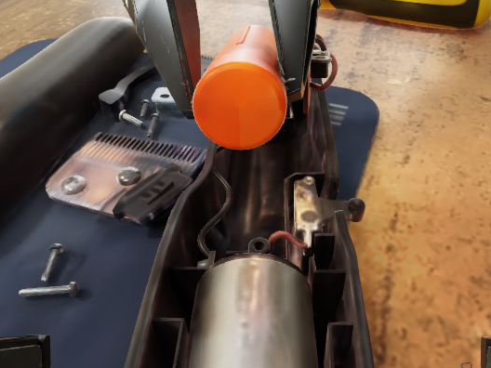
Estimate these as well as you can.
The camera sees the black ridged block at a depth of 15.8 cm.
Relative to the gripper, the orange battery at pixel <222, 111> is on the left.
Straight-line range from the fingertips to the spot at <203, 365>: 2.5 cm.
